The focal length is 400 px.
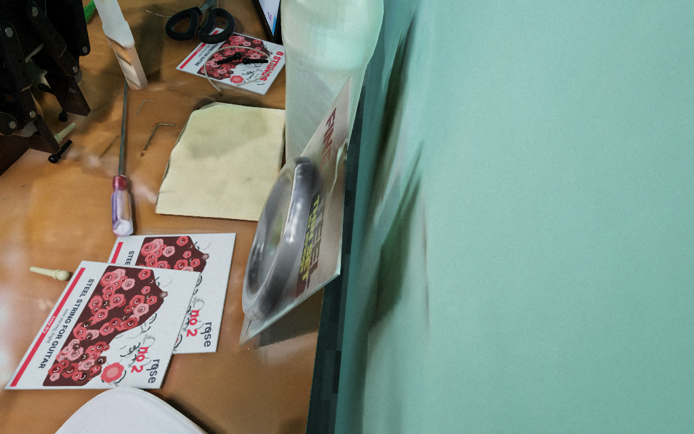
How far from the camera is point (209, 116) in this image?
39.7 cm

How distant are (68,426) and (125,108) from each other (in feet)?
0.96

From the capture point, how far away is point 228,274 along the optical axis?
30.9cm

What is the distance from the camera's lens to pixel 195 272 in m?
0.30

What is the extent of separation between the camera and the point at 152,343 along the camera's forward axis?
272 mm

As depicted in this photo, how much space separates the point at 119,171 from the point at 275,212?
0.548 feet

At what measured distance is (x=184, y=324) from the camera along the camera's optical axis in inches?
11.16

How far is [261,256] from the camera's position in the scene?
0.28 m

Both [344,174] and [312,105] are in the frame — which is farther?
[312,105]

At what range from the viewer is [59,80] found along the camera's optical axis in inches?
12.49

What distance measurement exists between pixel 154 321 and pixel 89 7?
16.72 inches

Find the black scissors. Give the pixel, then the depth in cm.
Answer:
[205, 30], 47.4 cm

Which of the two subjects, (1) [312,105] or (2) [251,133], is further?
(2) [251,133]

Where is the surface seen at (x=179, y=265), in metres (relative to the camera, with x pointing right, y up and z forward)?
(-0.130, -0.038, 0.309)

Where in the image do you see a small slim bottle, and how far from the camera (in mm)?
[118, 25], 365 mm

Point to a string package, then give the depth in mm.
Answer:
(102, 324), 276 mm

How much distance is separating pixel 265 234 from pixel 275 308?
0.09m

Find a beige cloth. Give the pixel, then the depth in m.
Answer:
(238,159), 0.368 m

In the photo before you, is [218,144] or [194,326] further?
[218,144]

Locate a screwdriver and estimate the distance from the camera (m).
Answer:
(119,218), 0.313 m

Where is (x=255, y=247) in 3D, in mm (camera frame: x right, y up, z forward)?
(-66, -22, 289)

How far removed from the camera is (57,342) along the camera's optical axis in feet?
0.88
